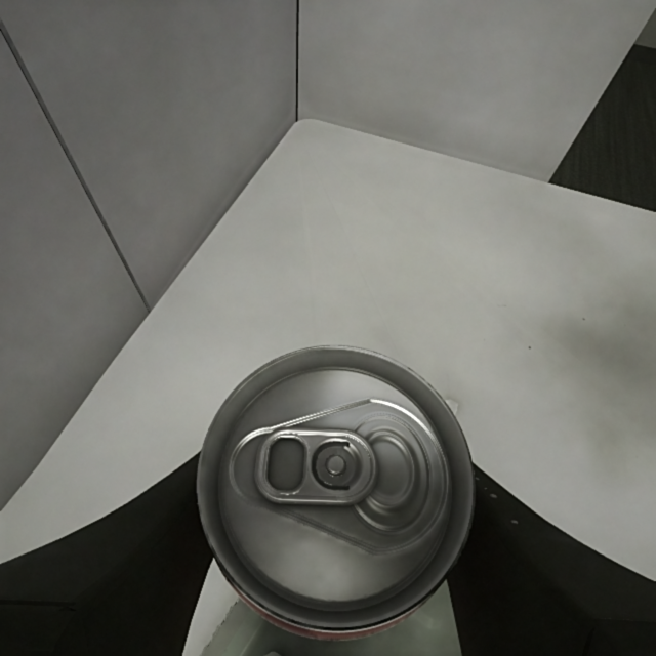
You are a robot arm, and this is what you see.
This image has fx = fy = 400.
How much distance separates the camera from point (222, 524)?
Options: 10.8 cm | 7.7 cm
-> 7.7 cm
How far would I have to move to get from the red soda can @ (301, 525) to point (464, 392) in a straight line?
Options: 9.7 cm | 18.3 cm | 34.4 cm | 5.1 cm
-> 34.4 cm
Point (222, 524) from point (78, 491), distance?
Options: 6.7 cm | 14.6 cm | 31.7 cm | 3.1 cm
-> 31.7 cm
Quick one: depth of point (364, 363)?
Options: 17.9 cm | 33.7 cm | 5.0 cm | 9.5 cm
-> 9.5 cm
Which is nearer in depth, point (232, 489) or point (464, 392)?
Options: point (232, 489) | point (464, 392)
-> point (232, 489)
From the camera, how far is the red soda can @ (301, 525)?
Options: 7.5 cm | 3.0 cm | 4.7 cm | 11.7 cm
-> 7.5 cm
